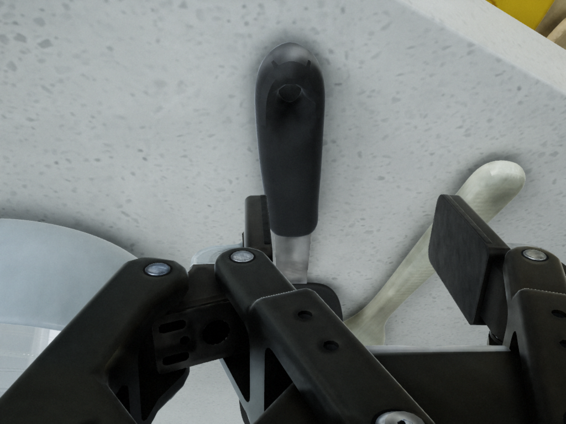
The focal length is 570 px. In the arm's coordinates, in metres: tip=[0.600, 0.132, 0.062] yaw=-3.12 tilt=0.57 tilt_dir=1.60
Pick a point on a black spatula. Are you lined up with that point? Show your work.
Black spatula: pixel (297, 201)
Going straight down, the gripper lands at: (326, 57)
Error right in the image ≈ -0.007 m
Error up in the image ≈ -0.069 m
Image right, in the arm's axes = (cos(yaw), sin(yaw)) = (cos(-3.12), sin(-3.12)) = (-1.000, -0.022)
Image up, in the arm's axes = (-sin(yaw), cos(yaw)) = (0.022, -1.000)
Move = error right · image right + error up · image up = -0.007 · (-1.000, -0.022) + (-0.069) · (0.022, -1.000) = (0.005, 0.069) m
Target = tip + move = (0.600, 0.132) + (0.005, 0.069) = (0.605, 0.201) m
Length of the move = √(0.005² + 0.069²) = 0.069 m
Lined up (within 0.02 m)? 0.069 ≥ 0.02, so no
